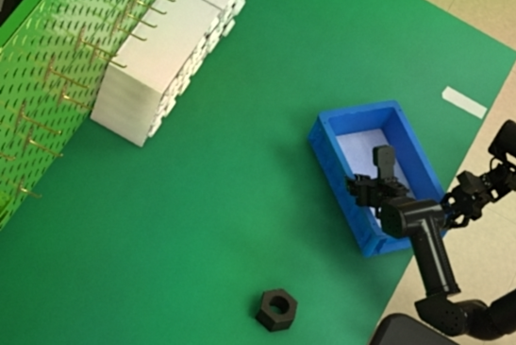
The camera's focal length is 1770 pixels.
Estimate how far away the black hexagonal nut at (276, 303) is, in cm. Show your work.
Physical size ≈ 10.7 cm
Opposite edges: (271, 332), (280, 288)
Size in the image = √((280 − 271)² + (332 − 288)²) = 45 px
Depth = focal length × physical size ÷ size in the image = 1770 × 10.7 ÷ 45 = 420.9 cm
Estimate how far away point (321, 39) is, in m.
4.784
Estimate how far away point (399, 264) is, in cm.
441.5
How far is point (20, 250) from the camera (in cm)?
411.3
